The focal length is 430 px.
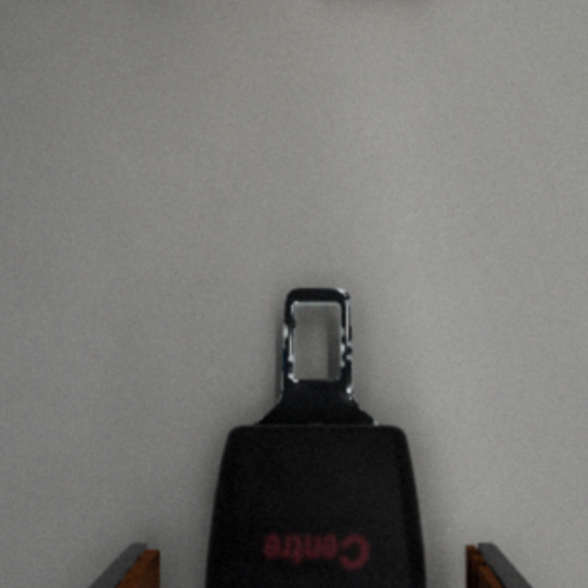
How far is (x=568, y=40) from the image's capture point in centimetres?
18.5

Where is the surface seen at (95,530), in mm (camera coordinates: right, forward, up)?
(-55, 123, -67)

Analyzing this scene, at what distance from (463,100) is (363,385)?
0.126 meters

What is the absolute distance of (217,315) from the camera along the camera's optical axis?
146mm

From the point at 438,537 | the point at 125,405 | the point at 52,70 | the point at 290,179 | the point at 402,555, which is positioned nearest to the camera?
the point at 402,555

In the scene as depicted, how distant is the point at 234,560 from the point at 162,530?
4.1cm

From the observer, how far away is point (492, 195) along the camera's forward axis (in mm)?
157

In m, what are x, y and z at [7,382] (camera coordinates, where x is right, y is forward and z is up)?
(-0.090, 0.142, -0.028)

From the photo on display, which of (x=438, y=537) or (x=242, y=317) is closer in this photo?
(x=438, y=537)

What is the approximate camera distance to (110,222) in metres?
0.163

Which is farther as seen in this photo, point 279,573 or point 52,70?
point 52,70

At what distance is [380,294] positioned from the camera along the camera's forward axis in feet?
0.474

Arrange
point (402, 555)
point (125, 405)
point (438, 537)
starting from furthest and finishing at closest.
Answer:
point (125, 405) > point (438, 537) > point (402, 555)

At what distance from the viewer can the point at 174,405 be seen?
135 mm

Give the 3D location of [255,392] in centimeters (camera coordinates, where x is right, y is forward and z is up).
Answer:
(-1.2, 13.5, -3.1)

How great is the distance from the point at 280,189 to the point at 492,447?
0.114m

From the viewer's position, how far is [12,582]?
4.71 inches

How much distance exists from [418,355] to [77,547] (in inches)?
4.45

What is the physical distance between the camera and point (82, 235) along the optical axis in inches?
6.35

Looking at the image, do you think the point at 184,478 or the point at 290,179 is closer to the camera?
the point at 184,478

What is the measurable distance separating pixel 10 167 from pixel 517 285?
19.4cm

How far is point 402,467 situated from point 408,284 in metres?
0.066

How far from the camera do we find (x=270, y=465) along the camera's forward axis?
0.100 meters
